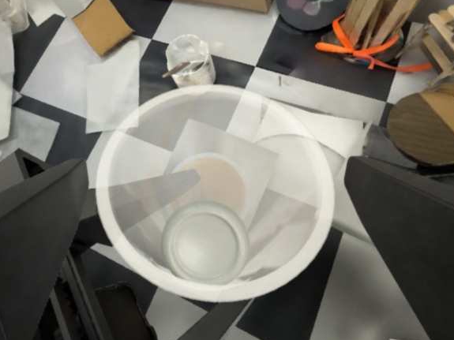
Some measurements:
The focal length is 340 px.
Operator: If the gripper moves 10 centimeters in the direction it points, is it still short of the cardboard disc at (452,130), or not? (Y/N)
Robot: Y
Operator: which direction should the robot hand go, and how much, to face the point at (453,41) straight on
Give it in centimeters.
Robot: Correction is 22.8 centimeters to the right and 1.5 centimeters up.
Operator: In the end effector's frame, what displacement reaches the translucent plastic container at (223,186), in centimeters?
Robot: It needs 0.9 centimeters to the right, 3.7 centimeters down and 5.2 centimeters forward.
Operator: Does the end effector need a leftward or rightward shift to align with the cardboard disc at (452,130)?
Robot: It's right for the cardboard disc at (452,130).
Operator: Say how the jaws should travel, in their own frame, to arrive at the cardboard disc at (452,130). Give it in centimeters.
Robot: The TCP reaches the cardboard disc at (452,130) after a tool-frame translation of 23.3 centimeters to the right, 6.2 centimeters down and 18.7 centimeters forward.
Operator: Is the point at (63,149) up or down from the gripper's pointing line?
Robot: For pointing at the point at (63,149), the required vertical shift in the gripper's frame is down.
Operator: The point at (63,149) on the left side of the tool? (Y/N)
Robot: Y
